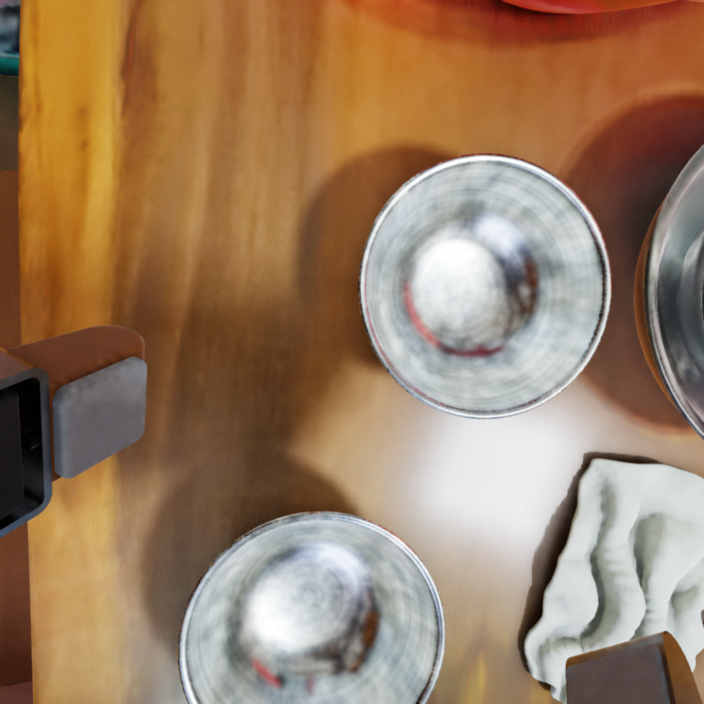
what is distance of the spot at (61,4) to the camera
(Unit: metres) Depth: 0.299 metres.
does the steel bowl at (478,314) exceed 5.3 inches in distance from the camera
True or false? true
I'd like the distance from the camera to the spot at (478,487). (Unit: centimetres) About 34.2 centimetres.
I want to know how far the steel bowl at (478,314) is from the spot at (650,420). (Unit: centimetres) About 12.3 centimetres apart.
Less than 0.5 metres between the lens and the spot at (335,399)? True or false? true
